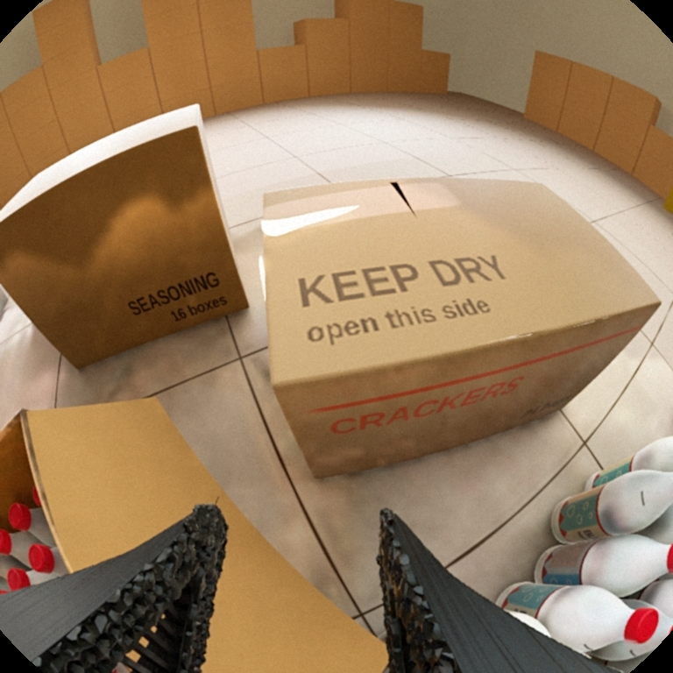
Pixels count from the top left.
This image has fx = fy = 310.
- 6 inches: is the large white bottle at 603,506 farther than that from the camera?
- Yep
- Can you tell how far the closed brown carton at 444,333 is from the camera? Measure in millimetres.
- 181 millimetres, roughly.
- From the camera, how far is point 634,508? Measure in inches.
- Looks like 6.4 inches.
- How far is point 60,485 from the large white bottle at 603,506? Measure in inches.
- Close to 19.4 inches.
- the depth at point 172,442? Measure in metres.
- It's 0.252 metres away.
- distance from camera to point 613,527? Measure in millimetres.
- Looks like 180 millimetres.
